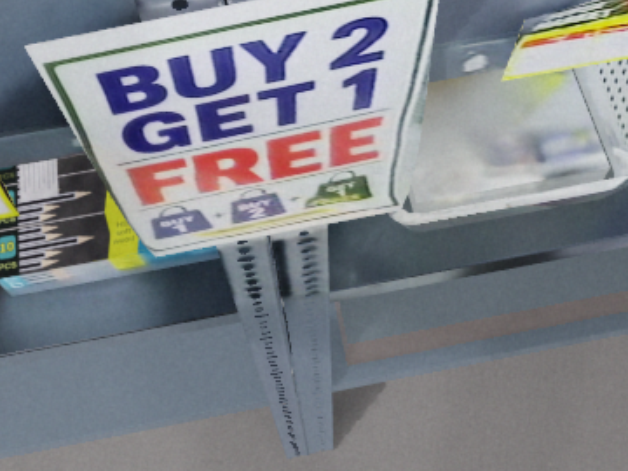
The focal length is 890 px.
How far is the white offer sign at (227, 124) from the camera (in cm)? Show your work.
Actual span ≈ 20.5 cm
Opposite edges: (85, 153), (427, 84)
Apparent span = √((427 - 85)² + (153 - 84)²) = 349 px
Distance = focal length × actual span / apparent span = 890 × 20.5 / 349 = 52.3 cm
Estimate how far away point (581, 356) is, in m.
1.719
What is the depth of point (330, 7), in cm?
45.9
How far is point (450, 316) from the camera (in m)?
1.151
